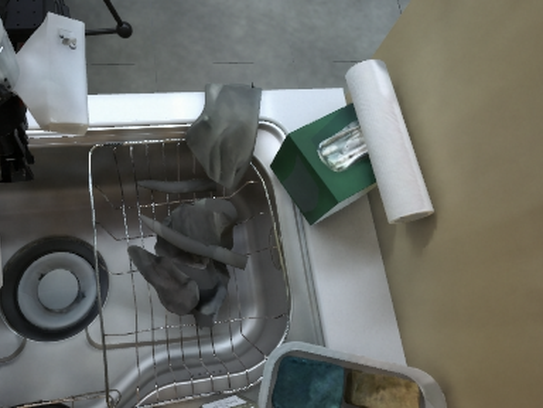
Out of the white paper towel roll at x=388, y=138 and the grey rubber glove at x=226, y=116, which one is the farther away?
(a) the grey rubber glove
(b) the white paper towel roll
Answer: (a) the grey rubber glove
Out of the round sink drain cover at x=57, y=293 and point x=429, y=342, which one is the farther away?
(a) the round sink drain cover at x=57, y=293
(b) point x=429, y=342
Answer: (a) the round sink drain cover at x=57, y=293
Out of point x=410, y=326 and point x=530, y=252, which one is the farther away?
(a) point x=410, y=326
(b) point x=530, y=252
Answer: (a) point x=410, y=326
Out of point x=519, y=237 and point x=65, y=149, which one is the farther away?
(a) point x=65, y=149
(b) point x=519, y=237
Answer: (a) point x=65, y=149
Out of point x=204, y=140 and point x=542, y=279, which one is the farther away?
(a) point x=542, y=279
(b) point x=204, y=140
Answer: (b) point x=204, y=140
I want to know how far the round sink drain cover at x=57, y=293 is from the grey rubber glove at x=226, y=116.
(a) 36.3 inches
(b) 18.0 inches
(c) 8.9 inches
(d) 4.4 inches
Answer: (b) 18.0 inches
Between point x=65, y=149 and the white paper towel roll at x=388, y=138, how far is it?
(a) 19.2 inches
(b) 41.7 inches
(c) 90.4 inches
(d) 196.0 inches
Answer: (a) 19.2 inches
